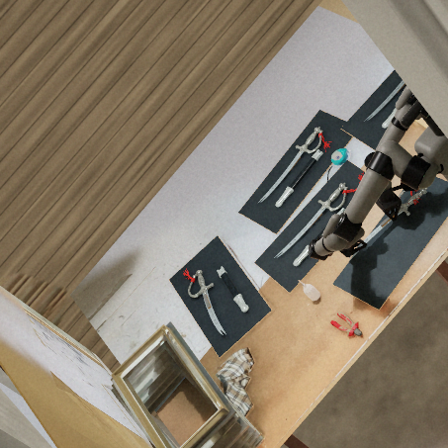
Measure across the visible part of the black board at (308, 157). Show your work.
Physical span ≈ 52.0 cm
Endpoints: (257, 223), (340, 118)
Span in the image = √((340 - 257)² + (223 - 118)²) = 134 px
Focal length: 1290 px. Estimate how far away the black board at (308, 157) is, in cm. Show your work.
Depth = focal length × physical span / span in the image = 1290 × 52.0 / 134 = 500.6 cm
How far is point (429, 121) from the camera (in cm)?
393.5
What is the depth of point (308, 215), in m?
4.803
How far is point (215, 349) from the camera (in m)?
4.680
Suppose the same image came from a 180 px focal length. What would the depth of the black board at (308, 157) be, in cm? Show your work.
Depth = focal length × physical span / span in the image = 180 × 52.0 / 134 = 69.9 cm
